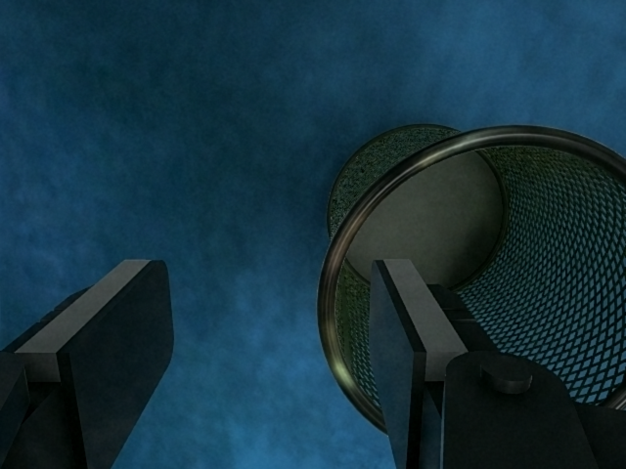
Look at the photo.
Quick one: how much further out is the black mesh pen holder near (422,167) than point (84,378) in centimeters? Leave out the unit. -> 4.3
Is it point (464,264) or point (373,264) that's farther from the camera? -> point (464,264)
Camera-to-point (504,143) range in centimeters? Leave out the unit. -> 10.3
